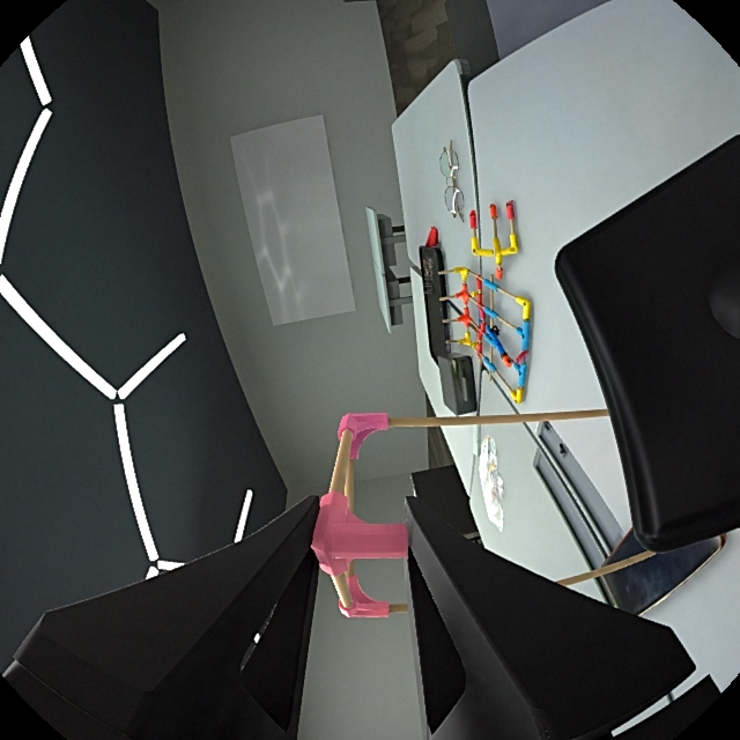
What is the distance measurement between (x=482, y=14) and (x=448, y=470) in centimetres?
179.2

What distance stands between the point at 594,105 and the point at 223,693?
353 millimetres

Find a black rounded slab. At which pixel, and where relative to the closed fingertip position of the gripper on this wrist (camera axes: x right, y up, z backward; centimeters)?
(438, 342), offset (19.5, 11.7, -81.7)

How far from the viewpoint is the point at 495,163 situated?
0.368m

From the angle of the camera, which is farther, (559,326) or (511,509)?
(511,509)

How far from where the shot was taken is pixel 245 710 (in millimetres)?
25

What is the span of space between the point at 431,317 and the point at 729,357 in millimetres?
941

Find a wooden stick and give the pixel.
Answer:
(579, 578)

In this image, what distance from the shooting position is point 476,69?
2.134 feet

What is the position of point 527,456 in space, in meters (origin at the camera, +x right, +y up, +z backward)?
(0.241, -0.132, -0.453)

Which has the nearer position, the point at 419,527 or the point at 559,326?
the point at 419,527

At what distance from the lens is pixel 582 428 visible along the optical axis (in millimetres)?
303

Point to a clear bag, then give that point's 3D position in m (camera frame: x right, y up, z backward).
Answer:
(495, 507), at (0.260, -0.284, -0.608)

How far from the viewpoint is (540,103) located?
0.227 meters

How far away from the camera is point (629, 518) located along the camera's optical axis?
0.220 m

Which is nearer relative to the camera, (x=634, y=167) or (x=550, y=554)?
(x=634, y=167)

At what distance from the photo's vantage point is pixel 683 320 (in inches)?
0.90

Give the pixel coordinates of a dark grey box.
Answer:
(460, 379)

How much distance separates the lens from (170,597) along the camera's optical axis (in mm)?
28

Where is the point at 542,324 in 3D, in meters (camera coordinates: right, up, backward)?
(0.210, 0.056, -0.361)

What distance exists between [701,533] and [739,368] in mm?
16
